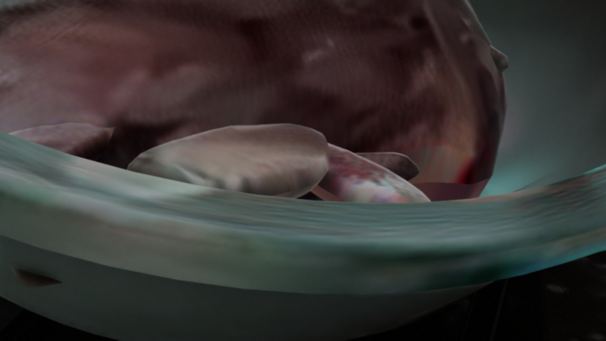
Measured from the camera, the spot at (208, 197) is 17.0 centimeters away.
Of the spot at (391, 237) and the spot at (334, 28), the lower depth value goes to the spot at (391, 237).
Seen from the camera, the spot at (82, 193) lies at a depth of 16.2 centimeters.
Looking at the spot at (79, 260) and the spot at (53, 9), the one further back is the spot at (53, 9).
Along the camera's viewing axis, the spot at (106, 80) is 24.9 centimeters out.
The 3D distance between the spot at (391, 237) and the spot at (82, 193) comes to 7.1 centimeters.
